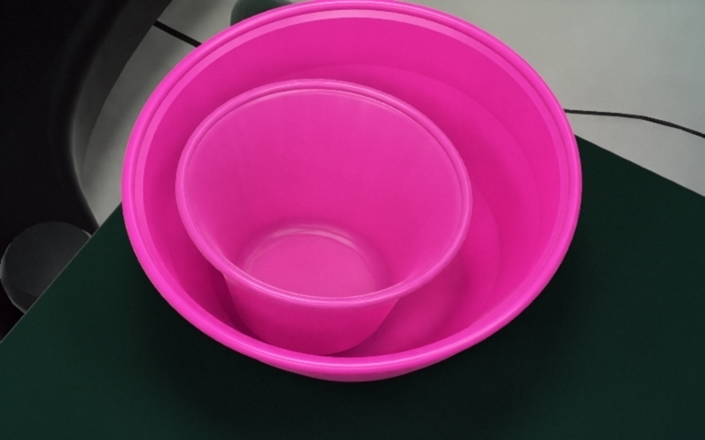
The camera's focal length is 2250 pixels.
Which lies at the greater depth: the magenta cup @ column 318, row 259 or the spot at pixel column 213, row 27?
The spot at pixel column 213, row 27.
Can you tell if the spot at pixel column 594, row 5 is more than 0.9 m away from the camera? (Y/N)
Y.
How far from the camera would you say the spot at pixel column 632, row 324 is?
1.03 m.
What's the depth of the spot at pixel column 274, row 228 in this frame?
1.04 m.
